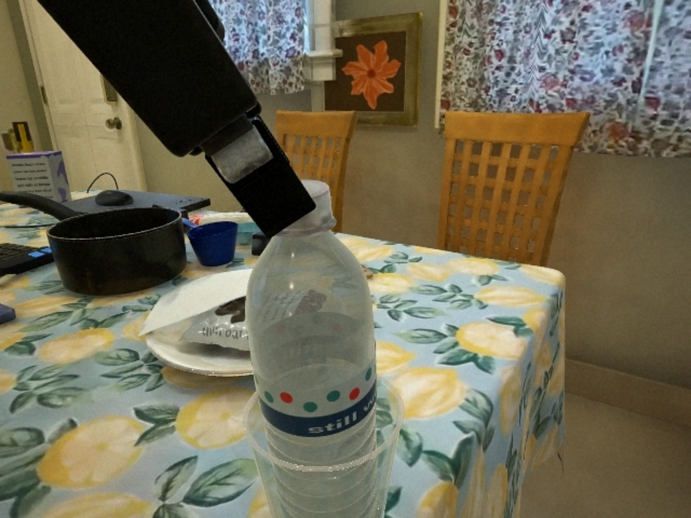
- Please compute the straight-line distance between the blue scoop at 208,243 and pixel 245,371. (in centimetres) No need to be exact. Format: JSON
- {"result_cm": 35}
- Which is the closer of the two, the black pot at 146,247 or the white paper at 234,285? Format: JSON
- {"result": "white paper"}
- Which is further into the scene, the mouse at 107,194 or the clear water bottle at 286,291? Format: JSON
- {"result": "mouse"}
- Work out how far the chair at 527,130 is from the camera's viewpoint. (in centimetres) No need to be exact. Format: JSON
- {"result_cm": 131}
